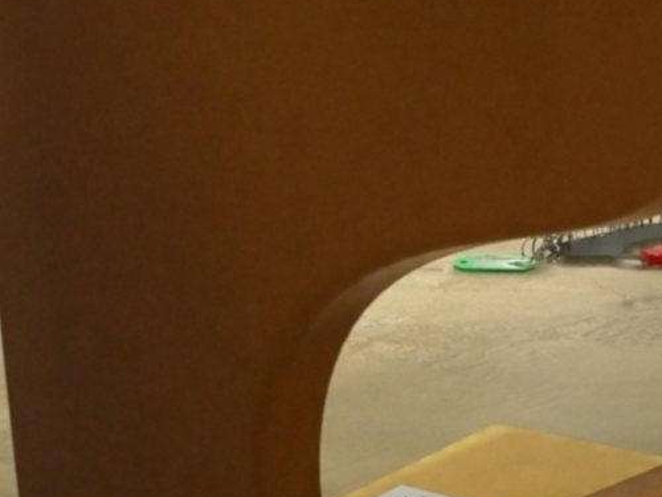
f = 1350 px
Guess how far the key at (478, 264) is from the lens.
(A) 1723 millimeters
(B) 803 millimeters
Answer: B
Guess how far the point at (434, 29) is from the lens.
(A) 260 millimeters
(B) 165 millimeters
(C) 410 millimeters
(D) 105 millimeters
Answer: B
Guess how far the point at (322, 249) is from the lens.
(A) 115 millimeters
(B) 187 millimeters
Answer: B
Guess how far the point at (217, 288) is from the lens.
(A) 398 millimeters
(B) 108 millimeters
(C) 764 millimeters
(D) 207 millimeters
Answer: D
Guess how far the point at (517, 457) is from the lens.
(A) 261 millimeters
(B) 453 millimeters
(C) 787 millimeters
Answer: B
